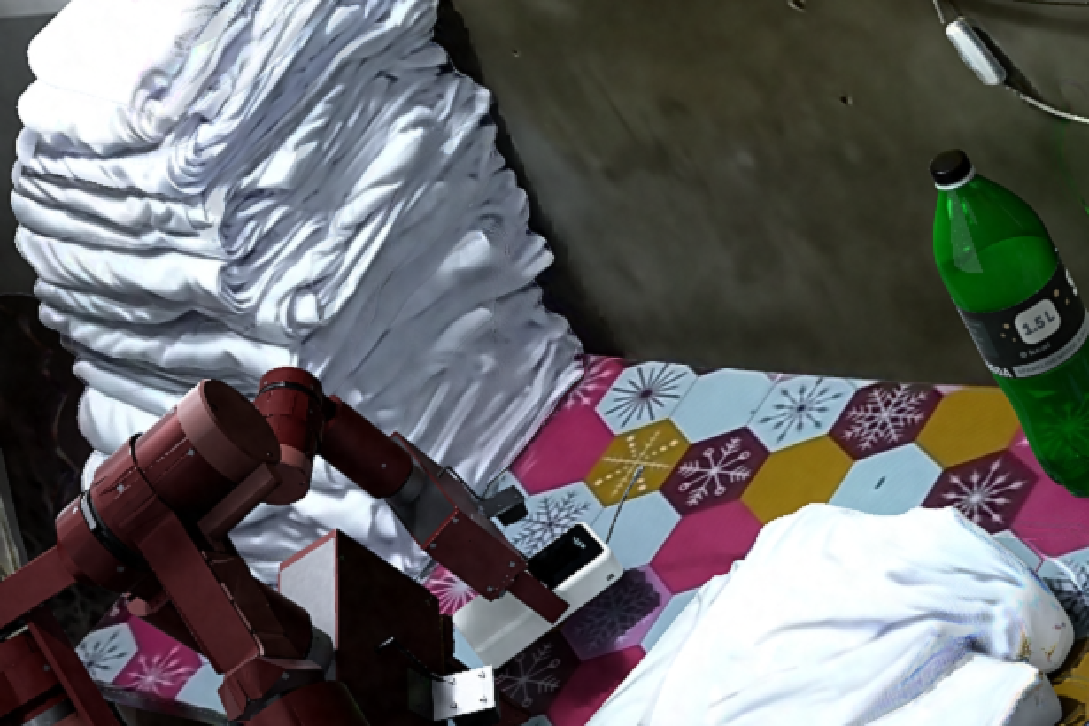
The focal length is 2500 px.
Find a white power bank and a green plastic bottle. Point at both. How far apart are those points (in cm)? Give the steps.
White power bank: pixel (590, 565), depth ≈ 210.8 cm
Green plastic bottle: pixel (1017, 291), depth ≈ 188.6 cm
Offset in the image plane ≈ 40.4 cm
Depth offset = 210.8 - 188.6 = 22.2 cm
Straight-line distance = √(offset in the image plane² + depth offset²) = √(40.4² + 22.2²) = 46.1 cm
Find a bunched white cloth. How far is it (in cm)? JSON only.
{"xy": [834, 599], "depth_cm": 187.5}
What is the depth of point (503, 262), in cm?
238.8
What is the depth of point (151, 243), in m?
2.185
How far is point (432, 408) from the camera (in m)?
2.342
